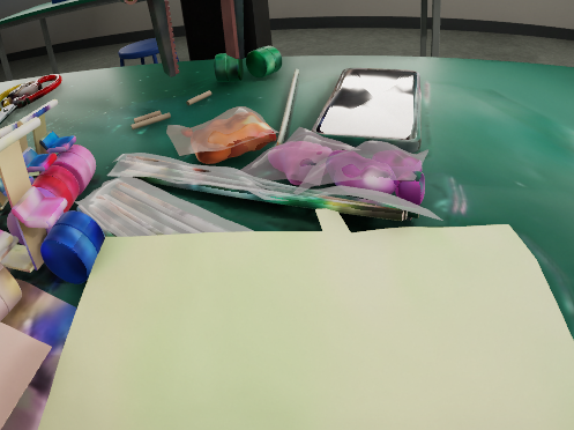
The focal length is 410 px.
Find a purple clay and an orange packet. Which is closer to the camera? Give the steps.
Purple clay: at (362, 170), depth ≈ 22.8 cm
Orange packet: at (231, 128), depth ≈ 28.0 cm
Compare the depths: 22.8 < 28.0
Answer: purple clay
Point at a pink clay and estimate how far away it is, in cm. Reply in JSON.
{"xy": [296, 165], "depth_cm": 25.3}
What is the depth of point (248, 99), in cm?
39.2
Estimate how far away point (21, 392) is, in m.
0.117
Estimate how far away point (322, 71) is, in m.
0.451
